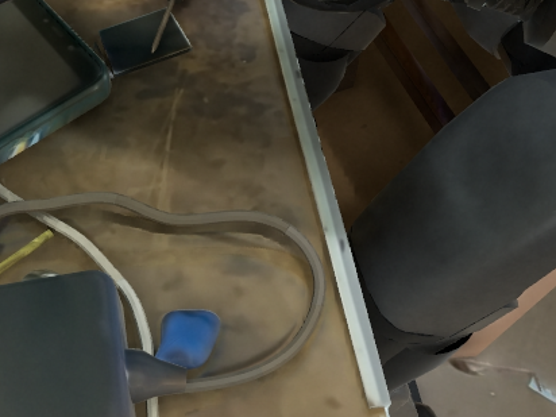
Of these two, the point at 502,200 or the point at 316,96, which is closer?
the point at 502,200

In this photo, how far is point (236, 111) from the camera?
1.137ft

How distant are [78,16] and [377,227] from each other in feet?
0.668

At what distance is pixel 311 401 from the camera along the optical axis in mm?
277

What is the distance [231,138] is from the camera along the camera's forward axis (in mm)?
338

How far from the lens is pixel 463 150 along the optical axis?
382 mm

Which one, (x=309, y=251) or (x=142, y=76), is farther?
(x=142, y=76)

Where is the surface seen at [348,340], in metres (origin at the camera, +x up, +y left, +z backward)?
(-0.053, -0.028, -0.291)

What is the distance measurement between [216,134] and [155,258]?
0.070 meters

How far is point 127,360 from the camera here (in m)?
0.260

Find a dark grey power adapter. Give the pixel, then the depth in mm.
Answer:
(54, 379), 249 mm

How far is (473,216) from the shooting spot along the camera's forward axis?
1.219 feet

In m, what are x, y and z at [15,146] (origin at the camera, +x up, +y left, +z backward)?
(0.028, 0.118, -0.321)

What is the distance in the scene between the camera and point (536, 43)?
172mm

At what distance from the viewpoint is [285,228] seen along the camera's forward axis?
298 mm

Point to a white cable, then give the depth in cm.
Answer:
(139,319), 28.6 cm

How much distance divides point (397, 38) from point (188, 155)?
0.670 metres

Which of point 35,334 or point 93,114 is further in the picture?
point 93,114

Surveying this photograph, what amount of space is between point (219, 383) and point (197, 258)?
58mm
